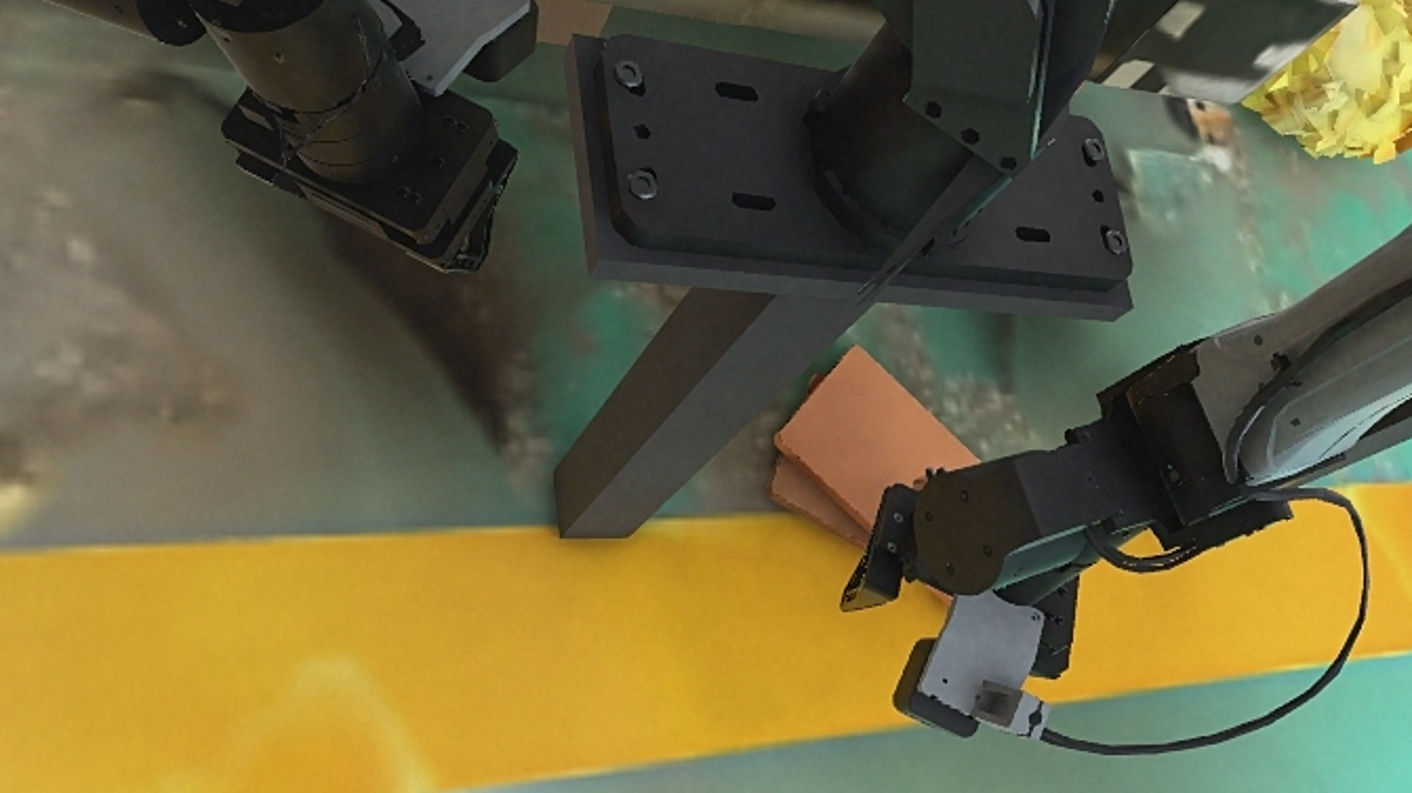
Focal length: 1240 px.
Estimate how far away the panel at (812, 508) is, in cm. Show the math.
Physical size ≈ 7.2 cm
Opposite edges: (772, 471), (851, 544)
Size in pixels = √((851 - 772)² + (544 - 471)²) = 108 px
Depth = focal length × physical size / size in pixels = 1240 × 7.2 / 108 = 82.7 cm
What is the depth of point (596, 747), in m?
0.697
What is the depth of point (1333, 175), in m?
1.168
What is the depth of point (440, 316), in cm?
73.1
